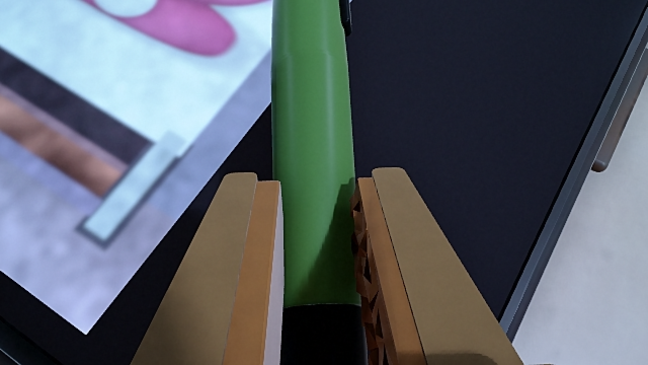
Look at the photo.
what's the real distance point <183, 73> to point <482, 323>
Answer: About 0.094 m apart.
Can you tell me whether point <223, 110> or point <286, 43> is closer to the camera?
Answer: Point <286, 43> is in front.
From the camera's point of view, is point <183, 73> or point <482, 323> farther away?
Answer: That would be point <183, 73>.
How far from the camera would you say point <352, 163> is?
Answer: It's 0.069 m away.
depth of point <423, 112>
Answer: Looks like 0.107 m.
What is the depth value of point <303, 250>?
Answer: 0.060 m from the camera.
